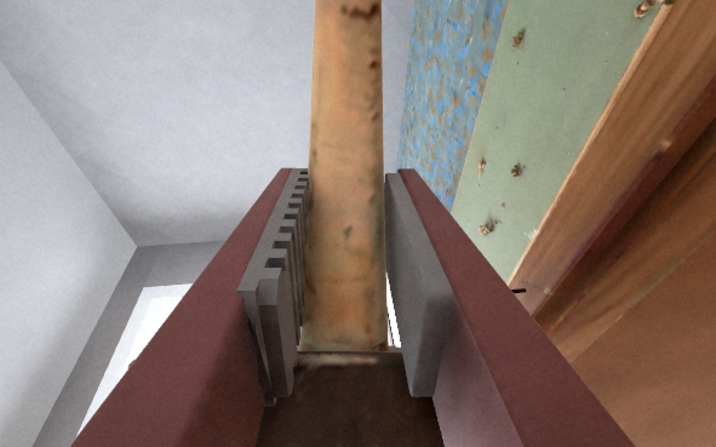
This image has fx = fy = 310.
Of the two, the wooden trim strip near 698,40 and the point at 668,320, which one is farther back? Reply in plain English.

The point at 668,320.

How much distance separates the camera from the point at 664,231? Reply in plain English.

7 cm or so.

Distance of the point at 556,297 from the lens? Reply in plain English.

About 9 cm.

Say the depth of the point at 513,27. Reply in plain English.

About 74 cm from the camera.

